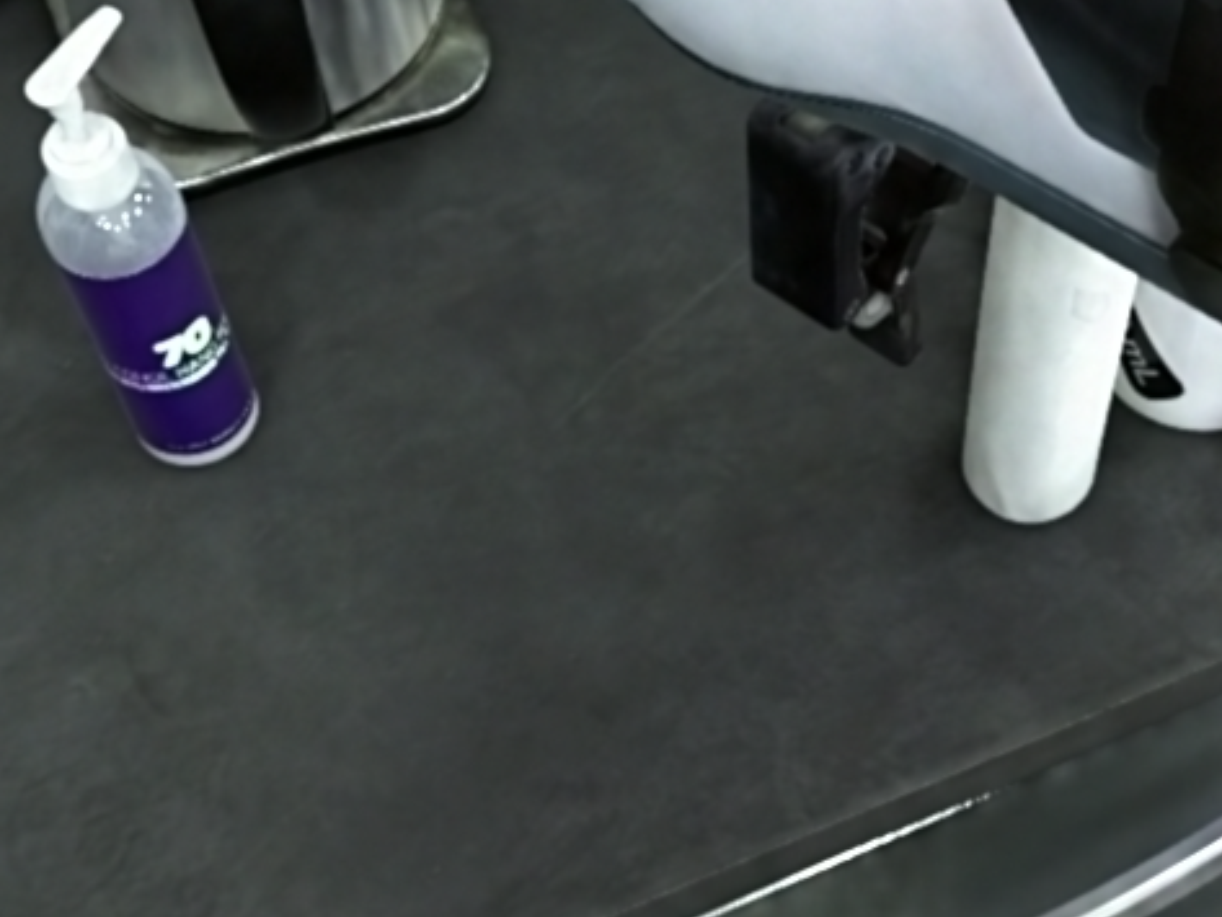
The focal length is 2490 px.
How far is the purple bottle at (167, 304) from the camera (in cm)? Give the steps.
Actual size ≈ 4.6 cm
Endpoints: (90, 334), (214, 287)
Size in pixels = √((214 − 90)² + (334 − 287)²) = 133 px
Depth = focal length × actual size / size in pixels = 2490 × 4.6 / 133 = 86.1 cm
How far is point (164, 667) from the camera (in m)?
0.919
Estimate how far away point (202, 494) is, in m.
0.955
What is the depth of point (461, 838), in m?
0.892
